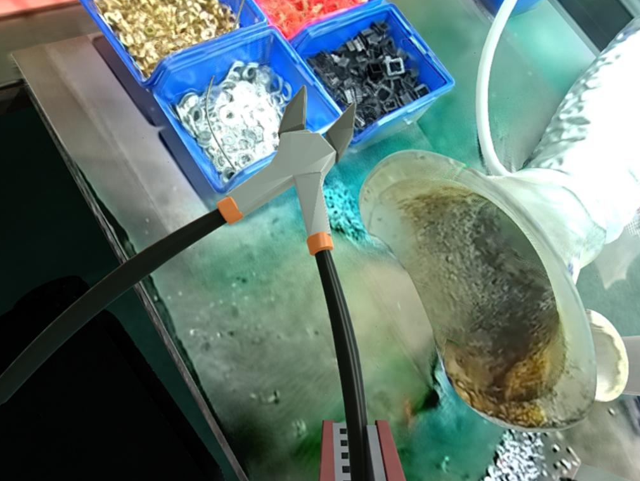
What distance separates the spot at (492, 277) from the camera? 33.9 centimeters
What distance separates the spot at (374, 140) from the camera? 39.7 centimeters
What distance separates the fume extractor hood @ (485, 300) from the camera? 33.2 centimeters
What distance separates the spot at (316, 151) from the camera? 12.8 centimeters
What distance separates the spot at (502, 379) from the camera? 28.1 centimeters
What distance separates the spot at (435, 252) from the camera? 33.4 centimeters
